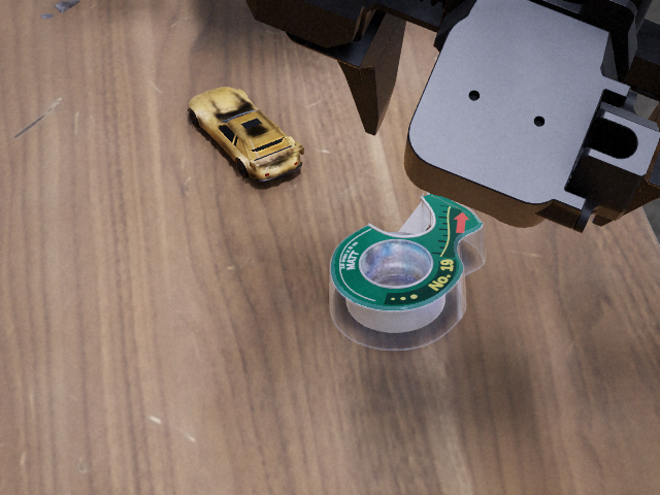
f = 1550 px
- Determine whether the yellow toy car at (265, 151) is located at a distance greater than 180 centimeters from the camera.
- no
- is the green tape dispenser at (383, 301) closer than 80 centimeters to the camera
- yes
- I'd like the distance from the camera to pixel (385, 458). (Unit: centimeters)
- 59.1 centimeters
- Can you estimate how far the yellow toy car at (265, 151) is from the green tape dispenser at (383, 301) (centimeters)?
- 13.0 centimeters
